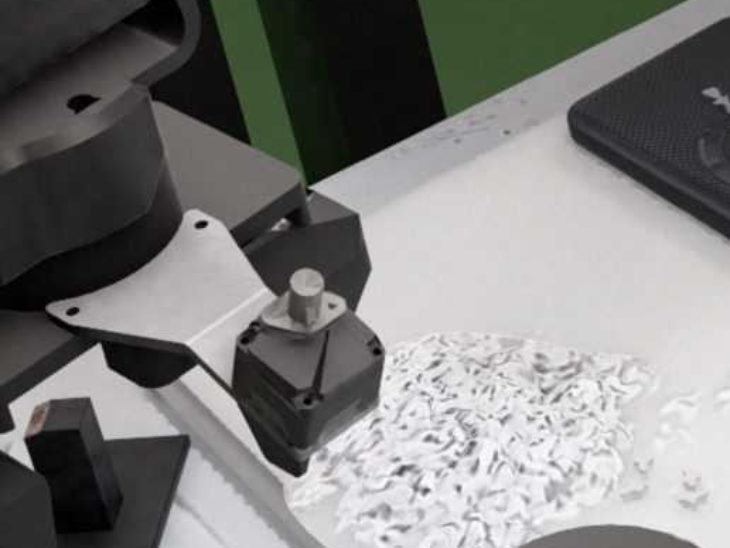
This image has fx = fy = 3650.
**Question:** Estimate the distance between the camera and the spot at (466, 387). (in centimeters) Roughly is fine. Format: JSON
**Answer:** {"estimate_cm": 109}

**Question:** Quick one: depth of the spot at (36, 132), in centimeters? Roughly is fine. Format: JSON
**Answer:** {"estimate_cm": 83}

**Question:** I want to know how far the spot at (531, 426) is from the camera. (in centimeters) Roughly is fine. Format: JSON
**Answer:** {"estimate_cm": 107}

**Question:** Depth reading at the spot at (204, 211), in centimeters? Roughly is fine. Format: JSON
**Answer:** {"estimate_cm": 88}

**Question:** How much distance separates the camera from the spot at (7, 105), in centimeters? Roughly is fine. Format: JSON
**Answer:** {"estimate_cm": 84}

**Question:** How far is the spot at (311, 220) from me, looking through this camera, in centimeters? Roughly is fine. Format: JSON
**Answer:** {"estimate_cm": 90}

